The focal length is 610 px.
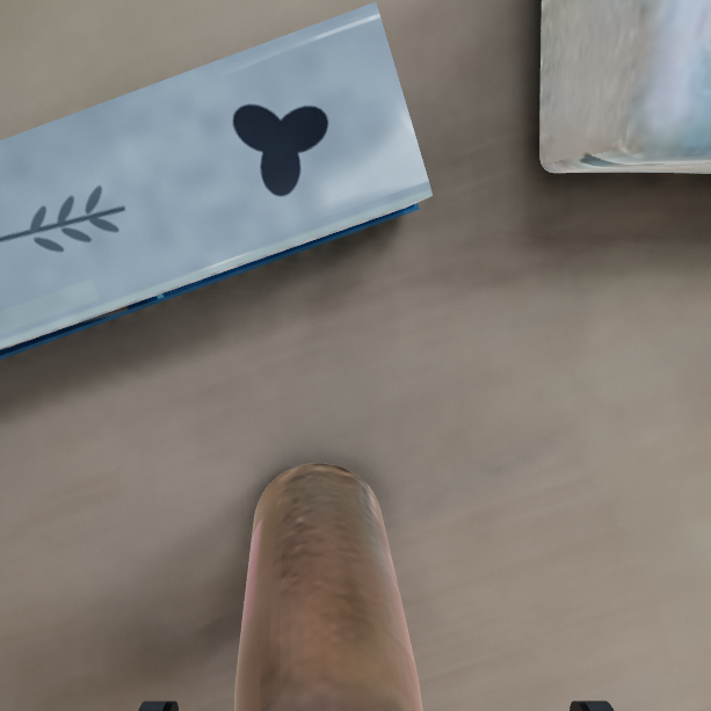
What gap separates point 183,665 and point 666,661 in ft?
0.712

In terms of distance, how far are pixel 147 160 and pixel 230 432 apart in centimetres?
13.0

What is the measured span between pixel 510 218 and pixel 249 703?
186mm

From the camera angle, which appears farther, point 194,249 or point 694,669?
point 694,669

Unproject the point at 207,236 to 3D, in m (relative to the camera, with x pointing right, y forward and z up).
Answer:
(-0.035, 0.145, 0.028)

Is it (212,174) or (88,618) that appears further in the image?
(88,618)

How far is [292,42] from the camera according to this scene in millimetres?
139

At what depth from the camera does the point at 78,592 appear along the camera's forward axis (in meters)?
0.255

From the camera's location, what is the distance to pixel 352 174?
5.71 inches

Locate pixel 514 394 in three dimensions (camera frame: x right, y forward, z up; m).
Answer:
(0.064, 0.251, -0.016)

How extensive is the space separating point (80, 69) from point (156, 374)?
0.371 feet

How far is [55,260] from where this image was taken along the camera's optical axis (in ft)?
0.473

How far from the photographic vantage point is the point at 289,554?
0.591ft

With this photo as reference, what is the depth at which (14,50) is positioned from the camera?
21.8cm

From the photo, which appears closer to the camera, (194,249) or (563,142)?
(194,249)

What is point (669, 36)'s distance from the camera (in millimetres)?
157

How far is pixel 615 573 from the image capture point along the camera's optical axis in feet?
0.880
